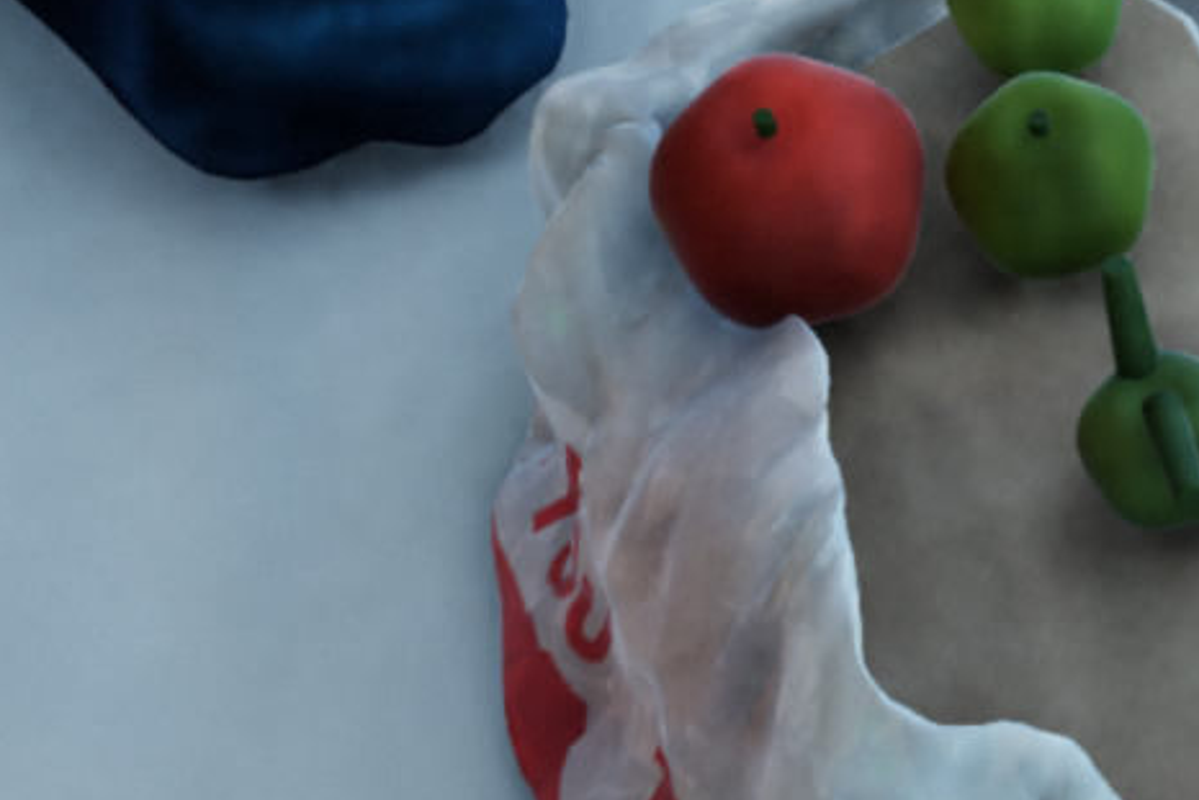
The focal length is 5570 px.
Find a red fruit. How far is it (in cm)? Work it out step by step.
Pixel: (829, 178)
Endpoints: (648, 191), (923, 191)
Size in pixels = 923 - 648 = 275 px
True size ≈ 6.5 cm
Depth = focal length × true size / size in pixels = 5570 × 6.5 / 275 = 131.7 cm
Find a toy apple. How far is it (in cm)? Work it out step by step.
Pixel: (1030, 214)
Endpoints: (981, 251), (1129, 104)
Size in pixels = √((1129 - 981)² + (251 - 104)²) = 209 px
True size ≈ 5.0 cm
Depth = focal length × true size / size in pixels = 5570 × 5.0 / 209 = 133.3 cm
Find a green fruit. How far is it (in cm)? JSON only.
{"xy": [1058, 24], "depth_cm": 135.1}
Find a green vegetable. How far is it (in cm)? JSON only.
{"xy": [1179, 472], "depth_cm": 125.8}
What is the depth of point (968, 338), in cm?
133.9
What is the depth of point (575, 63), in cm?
147.9
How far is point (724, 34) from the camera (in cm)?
137.3
